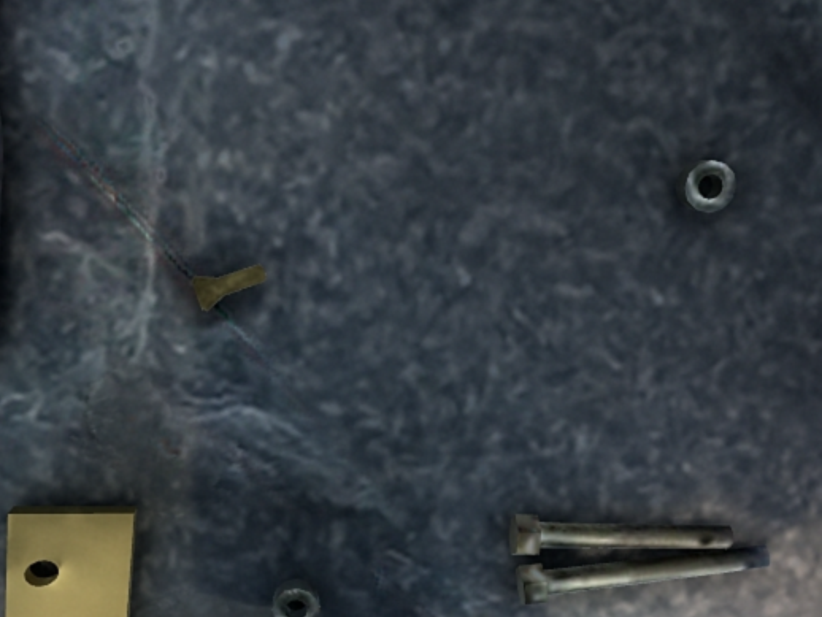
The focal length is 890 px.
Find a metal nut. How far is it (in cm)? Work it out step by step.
Pixel: (284, 613)
Edges: (272, 605), (318, 605)
Apparent size = 318 - 272 = 46 px
Physical size ≈ 1.0 cm
Distance = focal length × physical size / apparent size = 890 × 1.0 / 46 = 19.3 cm
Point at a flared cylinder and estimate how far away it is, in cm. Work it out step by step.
Pixel: (254, 273)
Edges: (196, 294), (263, 282)
Apparent size = √((263 - 196)² + (294 - 282)²) = 68 px
Physical size ≈ 1.5 cm
Distance = focal length × physical size / apparent size = 890 × 1.5 / 68 = 19.6 cm
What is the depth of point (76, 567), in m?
0.198
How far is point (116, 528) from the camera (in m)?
0.196
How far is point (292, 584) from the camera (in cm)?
20.2
